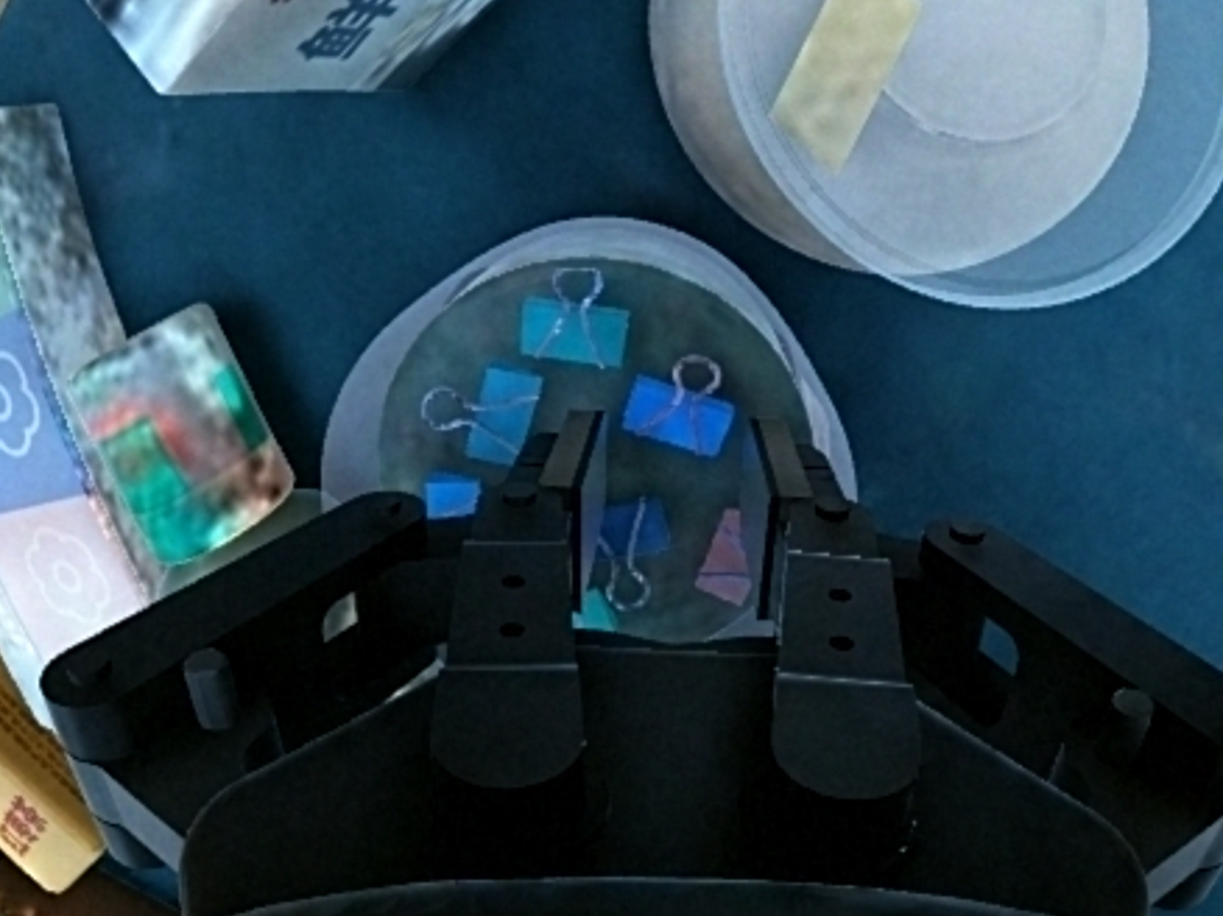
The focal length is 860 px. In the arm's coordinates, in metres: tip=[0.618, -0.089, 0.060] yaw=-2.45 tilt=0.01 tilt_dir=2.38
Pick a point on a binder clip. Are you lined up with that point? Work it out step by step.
Binder clip: at (651, 409)
Going straight down, the gripper lands at: (674, 450)
Gap right in the picture ~ -0.005 m
Gap up in the picture ~ 0.011 m
Picture right, in the arm's axes = (cos(yaw), sin(yaw)) = (cos(-2.45), sin(-2.45)) = (-0.770, -0.638)
Picture up, in the arm's axes = (-sin(yaw), cos(yaw)) = (0.638, -0.770)
Move = gap right * picture right + gap up * picture up = -0.005 * (-0.770, -0.638) + 0.011 * (0.638, -0.770) = (0.011, -0.005) m
Target = tip + move = (0.618, -0.089) + (0.011, -0.005) = (0.629, -0.094) m
Distance to move = sqrt(0.011**2 + (-0.005)**2) = 0.012 m
Lined up (within 0.02 m)? 0.012 < 0.02, so yes
